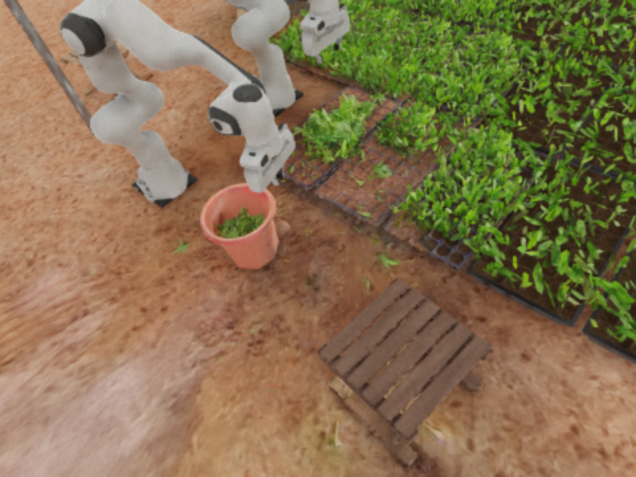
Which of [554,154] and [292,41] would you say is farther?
[292,41]

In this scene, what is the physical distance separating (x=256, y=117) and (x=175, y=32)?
289 mm

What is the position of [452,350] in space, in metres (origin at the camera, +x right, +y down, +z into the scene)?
(0.269, 0.224, 0.885)

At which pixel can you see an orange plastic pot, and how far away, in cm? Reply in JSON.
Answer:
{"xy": [252, 255], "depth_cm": 127.6}

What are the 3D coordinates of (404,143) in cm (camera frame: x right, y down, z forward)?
(28.8, -31.4, 146.2)

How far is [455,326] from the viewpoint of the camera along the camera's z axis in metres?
0.917

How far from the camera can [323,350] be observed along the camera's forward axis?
926 millimetres

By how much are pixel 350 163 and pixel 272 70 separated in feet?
1.716

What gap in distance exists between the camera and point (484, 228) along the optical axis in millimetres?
1209

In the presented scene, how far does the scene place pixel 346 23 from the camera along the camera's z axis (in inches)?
57.39

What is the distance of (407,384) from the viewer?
33.69 inches

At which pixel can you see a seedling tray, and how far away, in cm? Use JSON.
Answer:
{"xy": [485, 180], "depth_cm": 136.4}

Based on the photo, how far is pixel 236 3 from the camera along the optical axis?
1.572 m

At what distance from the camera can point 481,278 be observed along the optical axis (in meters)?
1.161

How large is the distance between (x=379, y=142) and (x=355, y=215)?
325 millimetres

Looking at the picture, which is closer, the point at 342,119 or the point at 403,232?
the point at 403,232

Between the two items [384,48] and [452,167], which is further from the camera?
[384,48]

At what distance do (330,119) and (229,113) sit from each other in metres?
0.575

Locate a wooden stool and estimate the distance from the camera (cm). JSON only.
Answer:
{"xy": [376, 410], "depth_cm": 84.1}

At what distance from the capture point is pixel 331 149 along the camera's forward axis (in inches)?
62.17
